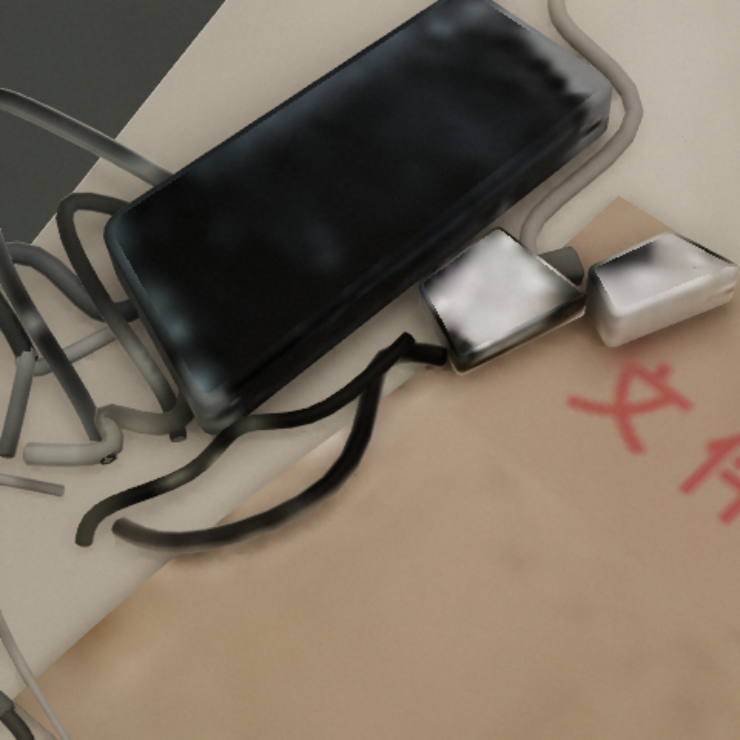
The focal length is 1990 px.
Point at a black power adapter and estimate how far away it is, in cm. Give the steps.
Location: (467, 99)
Opposite edges: (149, 335), (571, 53)
Span in pixels = √((571 − 149)² + (335 − 53)²) = 508 px
Real span ≈ 22.7 cm
Distance from the camera = focal length × real span ÷ span in pixels = 1990 × 22.7 ÷ 508 = 88.9 cm
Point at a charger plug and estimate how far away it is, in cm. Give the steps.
Location: (466, 310)
Opposite edges: (432, 329), (550, 265)
Span in pixels = √((550 − 432)² + (329 − 265)²) = 134 px
Real span ≈ 5.9 cm
Distance from the camera = focal length × real span ÷ span in pixels = 1990 × 5.9 ÷ 134 = 87.6 cm
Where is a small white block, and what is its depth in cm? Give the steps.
Location: (663, 284)
Opposite edges: (586, 311), (722, 256)
Span in pixels = √((722 − 586)² + (311 − 256)²) = 147 px
Real span ≈ 6.5 cm
Distance from the camera = focal length × real span ÷ span in pixels = 1990 × 6.5 ÷ 147 = 88.0 cm
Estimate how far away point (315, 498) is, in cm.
83.1
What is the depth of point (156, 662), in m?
0.817
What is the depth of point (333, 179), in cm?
86.6
